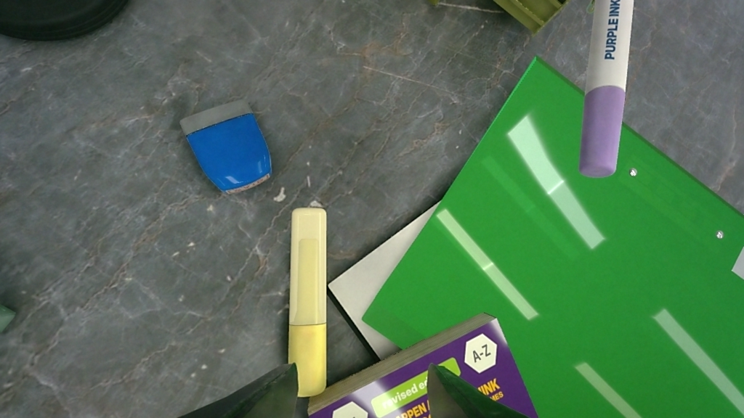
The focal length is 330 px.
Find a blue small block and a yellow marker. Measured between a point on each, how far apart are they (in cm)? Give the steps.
Blue small block: at (229, 164), depth ≈ 20.8 cm
Yellow marker: at (308, 310), depth ≈ 21.0 cm
Gap across the image ≈ 10.5 cm
Depth gap = 21.0 - 20.8 = 0.2 cm
Total distance = √(gap across the image² + depth gap²) = √(10.5² + 0.2²) = 10.5 cm
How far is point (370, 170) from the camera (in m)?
0.25
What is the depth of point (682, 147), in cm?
31.5
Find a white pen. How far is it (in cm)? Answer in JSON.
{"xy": [613, 39], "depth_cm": 12.1}
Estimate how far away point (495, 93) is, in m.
0.28
